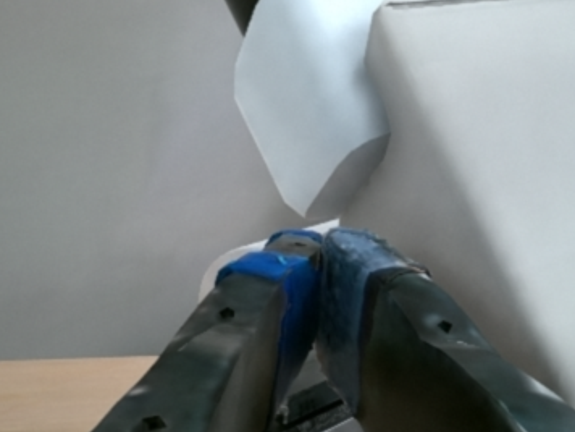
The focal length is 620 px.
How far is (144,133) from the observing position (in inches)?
44.48

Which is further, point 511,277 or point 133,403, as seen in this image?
point 511,277

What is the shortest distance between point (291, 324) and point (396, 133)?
0.148 ft

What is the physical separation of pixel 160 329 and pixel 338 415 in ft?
3.92

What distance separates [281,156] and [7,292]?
1.05m

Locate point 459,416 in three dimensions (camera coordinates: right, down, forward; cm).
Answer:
(1.9, 2.2, 6.7)

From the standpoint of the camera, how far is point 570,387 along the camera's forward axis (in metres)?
0.10

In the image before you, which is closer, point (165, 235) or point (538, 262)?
point (538, 262)

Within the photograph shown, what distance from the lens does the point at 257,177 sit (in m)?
1.41

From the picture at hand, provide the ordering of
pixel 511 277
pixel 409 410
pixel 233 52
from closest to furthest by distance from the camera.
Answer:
pixel 409 410
pixel 511 277
pixel 233 52

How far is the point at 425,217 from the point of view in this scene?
118 millimetres

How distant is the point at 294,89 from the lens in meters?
0.13

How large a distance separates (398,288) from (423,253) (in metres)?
0.04

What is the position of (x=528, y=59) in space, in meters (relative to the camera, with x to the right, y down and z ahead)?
(0.049, -0.032, 0.127)

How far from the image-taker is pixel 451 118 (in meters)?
0.11

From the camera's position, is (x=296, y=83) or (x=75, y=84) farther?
(x=75, y=84)

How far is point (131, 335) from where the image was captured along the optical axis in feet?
4.37

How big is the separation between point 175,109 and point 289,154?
1.06 m

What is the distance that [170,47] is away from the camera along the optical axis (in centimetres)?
109.2

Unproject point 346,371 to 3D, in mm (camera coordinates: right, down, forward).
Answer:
(10, 26, 103)

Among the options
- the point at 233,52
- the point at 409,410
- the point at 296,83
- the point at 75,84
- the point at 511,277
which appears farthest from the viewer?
the point at 233,52

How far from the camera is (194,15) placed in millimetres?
1100

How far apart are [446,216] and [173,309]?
1332mm
